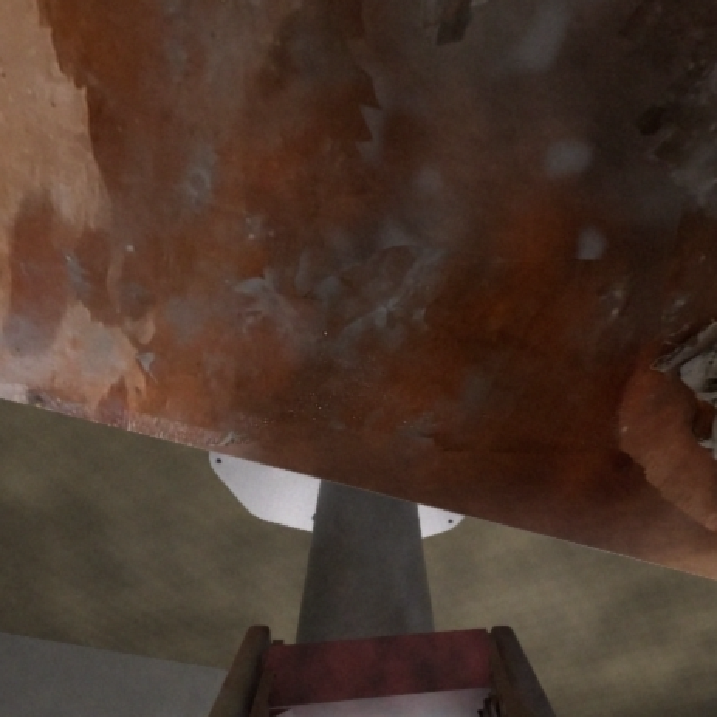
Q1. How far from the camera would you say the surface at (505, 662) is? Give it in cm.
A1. 5.9 cm.

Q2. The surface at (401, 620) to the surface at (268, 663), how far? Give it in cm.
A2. 38.1 cm.

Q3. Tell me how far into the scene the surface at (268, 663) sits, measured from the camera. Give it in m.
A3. 0.061 m.

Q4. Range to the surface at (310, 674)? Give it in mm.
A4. 60 mm.

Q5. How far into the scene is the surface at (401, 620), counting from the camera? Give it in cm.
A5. 37.2 cm.

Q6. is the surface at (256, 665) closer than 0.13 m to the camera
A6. Yep.

